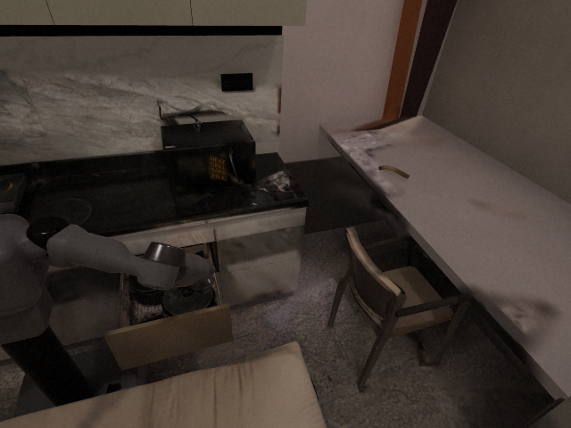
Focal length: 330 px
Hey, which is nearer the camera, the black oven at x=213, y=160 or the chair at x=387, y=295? The chair is the nearer one.
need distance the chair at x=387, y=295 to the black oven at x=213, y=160 Somewhere around 3.3 ft.
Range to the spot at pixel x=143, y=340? Estimated at 4.2 ft.
